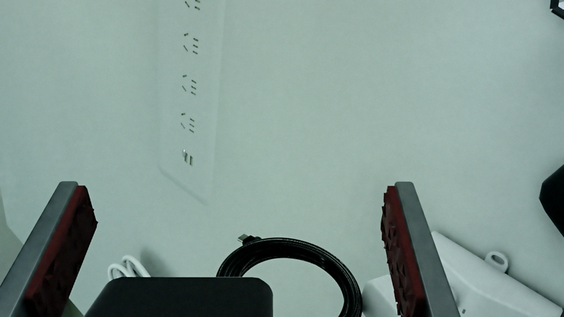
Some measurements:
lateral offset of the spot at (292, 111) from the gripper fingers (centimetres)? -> I'd say 2.2 centimetres right.
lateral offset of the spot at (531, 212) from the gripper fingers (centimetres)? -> I'd say 16.6 centimetres right.
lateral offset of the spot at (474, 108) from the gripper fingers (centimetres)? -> I'd say 13.3 centimetres right.
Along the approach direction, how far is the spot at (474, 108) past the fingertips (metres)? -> The spot at (474, 108) is 0.158 metres ahead.
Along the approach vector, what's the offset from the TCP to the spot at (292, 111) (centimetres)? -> About 24.8 centimetres.
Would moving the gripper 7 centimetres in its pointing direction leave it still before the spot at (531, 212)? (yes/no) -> Yes.
